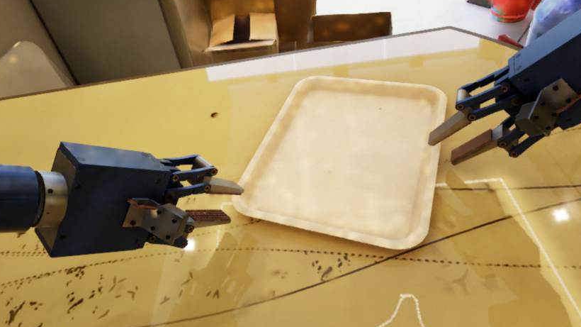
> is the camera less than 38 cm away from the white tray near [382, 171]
No.
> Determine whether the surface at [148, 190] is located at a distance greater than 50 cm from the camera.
No.
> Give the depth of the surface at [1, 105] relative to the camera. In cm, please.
Approx. 73.9 cm.
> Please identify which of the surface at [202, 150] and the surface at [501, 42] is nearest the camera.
The surface at [202, 150].
